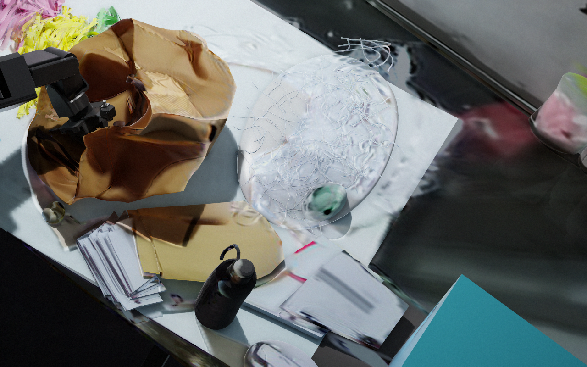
The depth at the black water bottle seen at (224, 302) is 4.1 m.
In this image, the depth of the surface at (309, 278) is roughly 4.3 m.
The surface at (295, 134) lies at roughly 4.5 m from the camera.
By my estimate, the surface at (272, 75) is 4.6 m from the camera.
Looking through the camera, the surface at (362, 107) is about 4.6 m away.
